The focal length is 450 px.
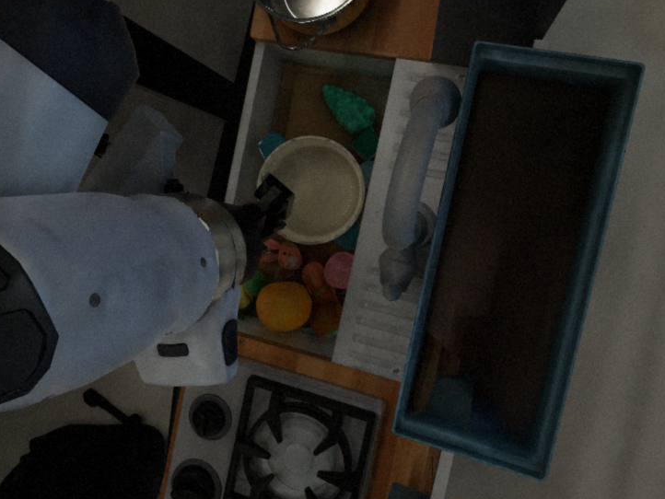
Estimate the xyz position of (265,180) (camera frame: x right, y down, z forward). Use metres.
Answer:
(-0.058, -0.060, 0.389)

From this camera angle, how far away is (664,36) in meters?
0.884

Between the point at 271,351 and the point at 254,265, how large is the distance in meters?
0.174

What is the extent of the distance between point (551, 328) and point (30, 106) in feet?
1.046

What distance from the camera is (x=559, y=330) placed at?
30.1 centimetres

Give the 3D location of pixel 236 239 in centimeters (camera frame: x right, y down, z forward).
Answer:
(-6.4, -0.7, 29.9)

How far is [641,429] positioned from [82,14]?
116.9cm

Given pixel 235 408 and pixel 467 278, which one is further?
pixel 235 408

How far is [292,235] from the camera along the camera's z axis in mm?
535

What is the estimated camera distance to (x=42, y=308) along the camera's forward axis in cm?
15.4

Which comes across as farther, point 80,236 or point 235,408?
point 235,408

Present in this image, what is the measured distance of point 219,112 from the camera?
0.917 meters

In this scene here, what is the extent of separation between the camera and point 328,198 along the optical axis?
22.26 inches

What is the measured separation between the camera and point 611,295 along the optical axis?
0.952 m

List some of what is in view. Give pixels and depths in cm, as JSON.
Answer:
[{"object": "blue planter", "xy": [521, 261], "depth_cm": 30.5}, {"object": "yellow rounded toy", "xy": [274, 300], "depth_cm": 52.1}, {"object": "tap spout", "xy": [433, 105], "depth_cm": 25.7}]

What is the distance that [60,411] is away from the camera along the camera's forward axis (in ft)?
4.135

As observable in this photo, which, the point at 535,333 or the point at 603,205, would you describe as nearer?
the point at 603,205

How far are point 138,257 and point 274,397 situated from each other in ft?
1.025
